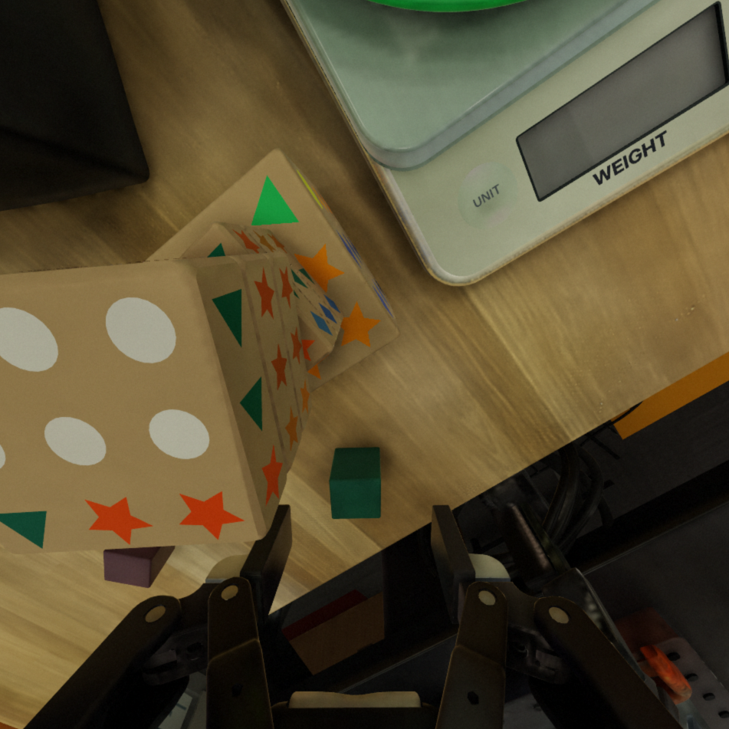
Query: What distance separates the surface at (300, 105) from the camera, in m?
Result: About 0.110 meters.
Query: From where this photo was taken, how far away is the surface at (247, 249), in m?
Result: About 0.052 meters.
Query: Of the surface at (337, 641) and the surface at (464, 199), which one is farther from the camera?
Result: The surface at (337, 641).
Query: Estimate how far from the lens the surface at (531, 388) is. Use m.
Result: About 0.153 meters.
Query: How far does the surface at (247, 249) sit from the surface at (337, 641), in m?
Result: About 1.742 meters.
